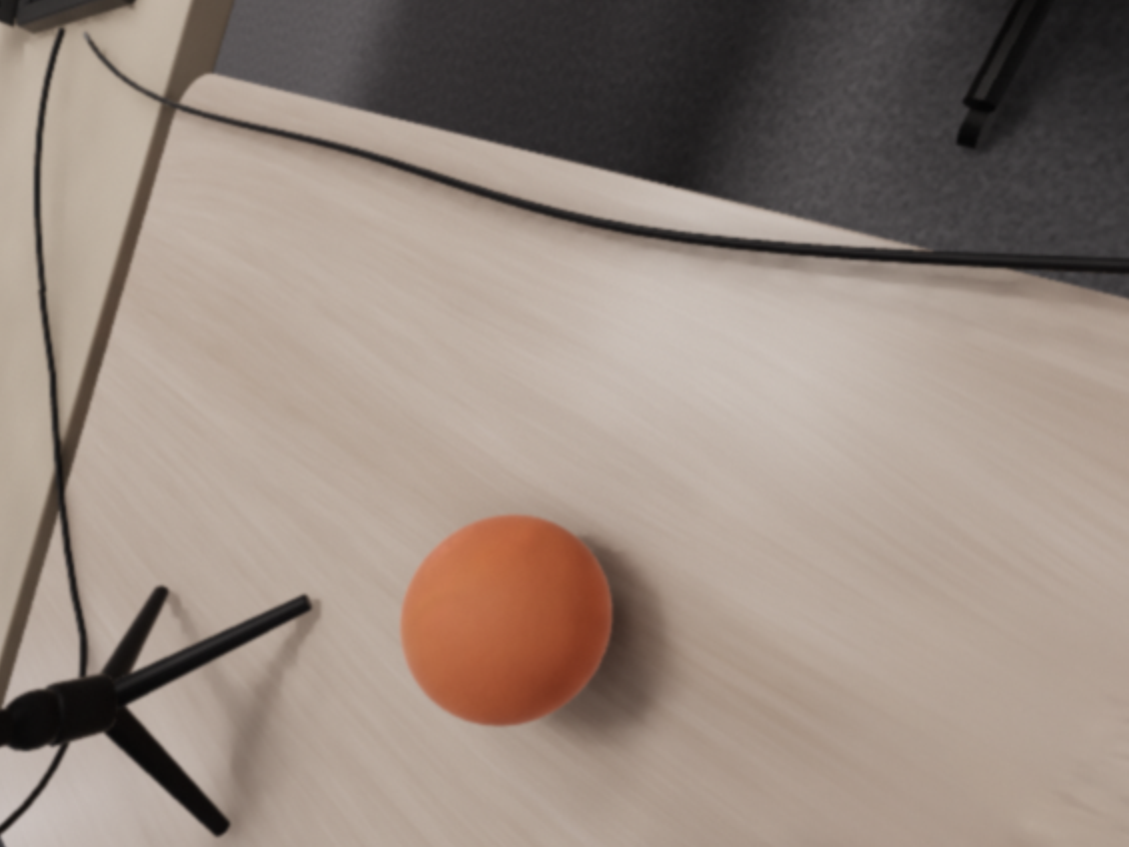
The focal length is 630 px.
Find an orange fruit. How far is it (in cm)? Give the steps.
Location: (478, 644)
Opposite edges: (429, 697), (583, 543)
Span in pixels = √((583 - 429)² + (697 - 543)²) = 218 px
True span ≈ 6.9 cm
Depth = focal length · true span / span in pixels = 630 · 6.9 / 218 = 19.9 cm
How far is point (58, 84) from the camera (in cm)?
56.4
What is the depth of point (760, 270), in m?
0.221
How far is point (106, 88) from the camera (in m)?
0.511
